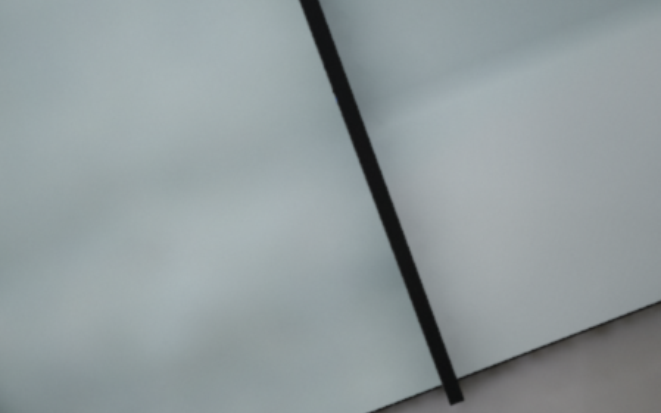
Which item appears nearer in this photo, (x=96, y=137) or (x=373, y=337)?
(x=96, y=137)

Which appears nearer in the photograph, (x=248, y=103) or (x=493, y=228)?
(x=248, y=103)

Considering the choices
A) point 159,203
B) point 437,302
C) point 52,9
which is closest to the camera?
point 52,9

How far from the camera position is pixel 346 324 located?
9.325 ft

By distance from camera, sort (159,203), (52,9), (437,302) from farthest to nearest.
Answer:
(437,302) → (159,203) → (52,9)

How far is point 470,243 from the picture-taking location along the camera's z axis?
2807 millimetres

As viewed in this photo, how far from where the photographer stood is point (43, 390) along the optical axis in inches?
109.97

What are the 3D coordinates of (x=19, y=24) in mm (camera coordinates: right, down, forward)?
(-518, -305, 2461)

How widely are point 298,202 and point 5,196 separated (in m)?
0.525

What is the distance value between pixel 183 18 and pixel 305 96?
26.2 cm

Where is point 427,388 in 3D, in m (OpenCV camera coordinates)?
(0.194, 0.364, 2.945)

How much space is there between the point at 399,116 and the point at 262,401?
646 millimetres

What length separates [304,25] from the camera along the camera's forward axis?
8.363 feet

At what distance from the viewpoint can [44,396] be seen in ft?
9.185

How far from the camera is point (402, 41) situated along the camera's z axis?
2595mm

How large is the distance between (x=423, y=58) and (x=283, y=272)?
0.486 meters

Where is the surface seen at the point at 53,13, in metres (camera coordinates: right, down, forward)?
(-0.462, -0.322, 2.463)

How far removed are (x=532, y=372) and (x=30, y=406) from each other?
978 mm

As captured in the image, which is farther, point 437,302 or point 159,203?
point 437,302

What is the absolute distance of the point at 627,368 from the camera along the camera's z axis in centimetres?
283.6

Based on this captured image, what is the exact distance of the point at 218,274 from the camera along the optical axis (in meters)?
2.744

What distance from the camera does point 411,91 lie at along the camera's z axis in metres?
2.642

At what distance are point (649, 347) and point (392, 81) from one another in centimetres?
75.0
